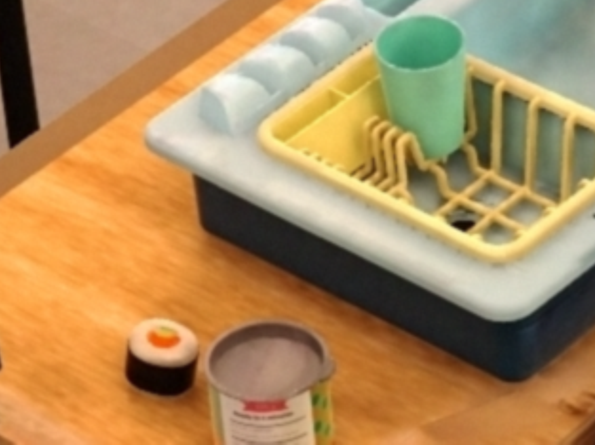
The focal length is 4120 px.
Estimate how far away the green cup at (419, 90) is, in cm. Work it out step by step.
True size: about 7.2 cm
Edges: (419, 15), (419, 146)
Size in the image = 146 - 15 = 131 px
Depth = focal length * true size / size in the image = 4120 * 7.2 / 131 = 226.4 cm
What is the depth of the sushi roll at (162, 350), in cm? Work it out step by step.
True size: about 4.2 cm
Edges: (162, 319), (162, 398)
Size in the image = 398 - 319 = 79 px
Depth = focal length * true size / size in the image = 4120 * 4.2 / 79 = 219.0 cm
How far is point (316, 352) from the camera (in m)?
2.15
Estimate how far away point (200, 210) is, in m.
2.31
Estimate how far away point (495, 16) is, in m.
2.36
